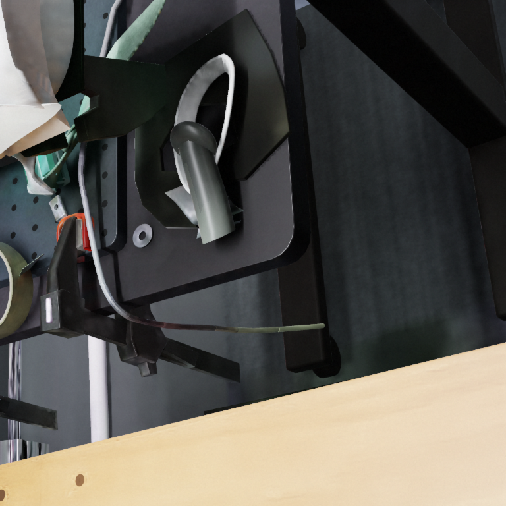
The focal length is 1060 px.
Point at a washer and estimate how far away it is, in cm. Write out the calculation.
Position in the image: (143, 244)
Endpoints: (137, 246), (148, 224)
Size in pixels = sqrt((148 - 137)**2 + (246 - 224)**2) = 25 px
True size ~ 1.9 cm
Distance = focal length * true size / size in pixels = 1060 * 1.9 / 25 = 80.6 cm
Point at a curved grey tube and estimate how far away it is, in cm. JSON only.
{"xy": [199, 181], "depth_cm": 76.8}
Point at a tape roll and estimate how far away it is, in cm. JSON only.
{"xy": [16, 265], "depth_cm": 85.7}
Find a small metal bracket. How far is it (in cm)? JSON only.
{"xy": [60, 209], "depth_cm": 86.5}
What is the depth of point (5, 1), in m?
0.643
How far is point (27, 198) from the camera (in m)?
0.899
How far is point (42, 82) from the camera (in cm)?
66.0
